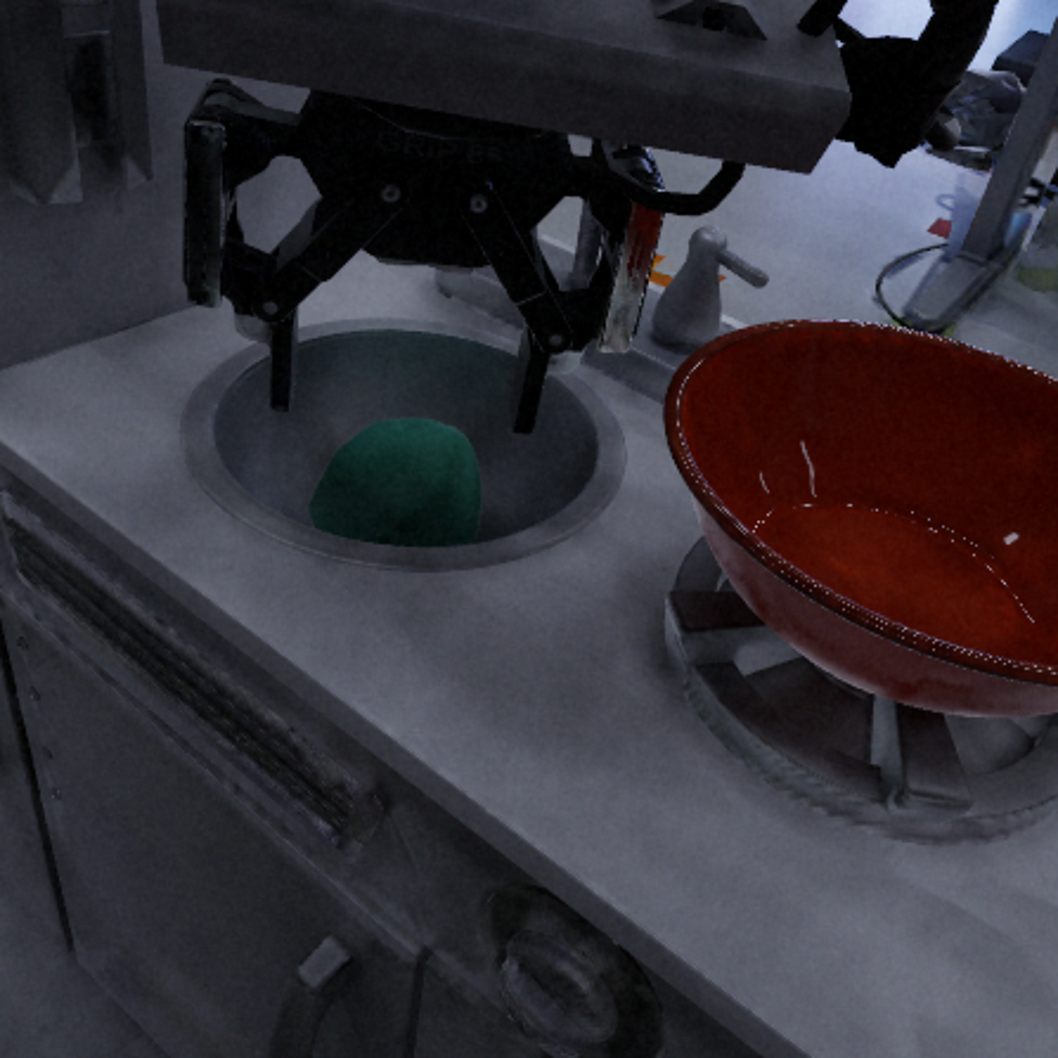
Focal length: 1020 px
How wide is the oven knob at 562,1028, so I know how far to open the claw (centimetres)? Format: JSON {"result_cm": 3.2}
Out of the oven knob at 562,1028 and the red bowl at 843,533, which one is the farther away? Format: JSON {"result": "red bowl"}
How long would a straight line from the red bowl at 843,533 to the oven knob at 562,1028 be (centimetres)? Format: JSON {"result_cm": 16.6}
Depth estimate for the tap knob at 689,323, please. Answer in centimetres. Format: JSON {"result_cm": 42.7}
